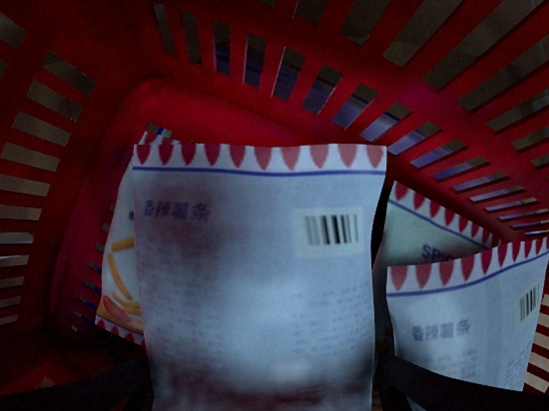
Operator: How far would my fingertips travel in a straight line to get to the spot at pixel (128, 133) in millimetres?
Robot: Distance from the fingertips to the spot at pixel (128, 133): 127 mm.
Operator: how far is the spot at pixel (66, 342) in front of gripper along the direction its pointing
(Unit: millimetres)
Robot: The fingertips would draw level with the spot at pixel (66, 342) after a forward move of 26 mm.
Operator: Quick one: is the spot at pixel (66, 342) leftward of the tool tip?
Robot: Yes
